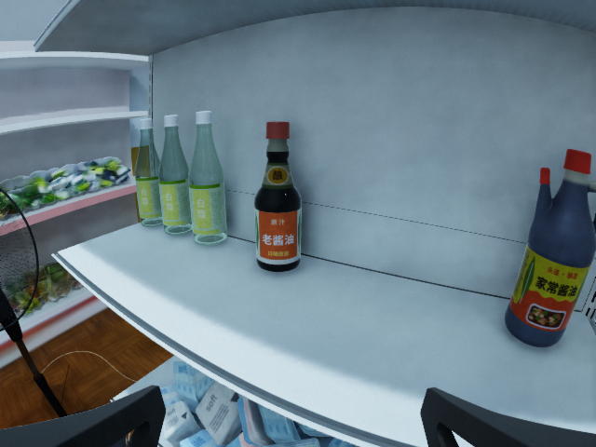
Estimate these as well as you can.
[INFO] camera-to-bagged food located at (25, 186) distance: 1246 mm
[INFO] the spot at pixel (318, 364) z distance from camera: 268 mm
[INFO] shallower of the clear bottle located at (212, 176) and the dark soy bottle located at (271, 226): the dark soy bottle
